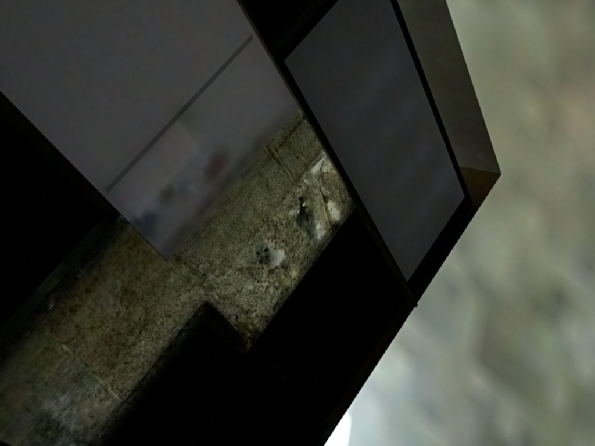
the point at (445,29) camera distance: 10.3 feet
the point at (5,382) camera distance: 6.2 feet
the point at (279,418) camera distance: 9.4 feet
the point at (278,263) camera distance: 8.5 feet
the point at (168,298) camera distance: 7.4 feet
the point at (207,392) camera distance: 8.2 feet
the point at (60,189) depth: 6.1 feet
line length the point at (168,298) to the point at (445,29): 6.5 feet
